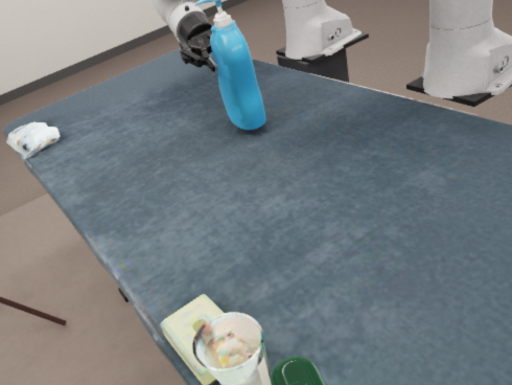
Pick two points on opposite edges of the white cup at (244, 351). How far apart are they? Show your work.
Actual size: about 7.4 cm
Endpoints: (217, 379), (263, 333)
Apparent size = sqrt((263 - 217)^2 + (379 - 333)^2) = 65 px
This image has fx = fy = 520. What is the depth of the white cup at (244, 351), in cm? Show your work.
Distance from the camera = focal length * actual size / apparent size = 520 * 7.4 / 65 = 59.2 cm
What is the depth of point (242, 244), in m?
0.875
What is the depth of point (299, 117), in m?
1.198
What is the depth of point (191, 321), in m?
0.718
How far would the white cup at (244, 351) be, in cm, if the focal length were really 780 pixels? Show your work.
Distance from the camera = focal length * actual size / apparent size = 780 * 7.4 / 65 = 88.8 cm
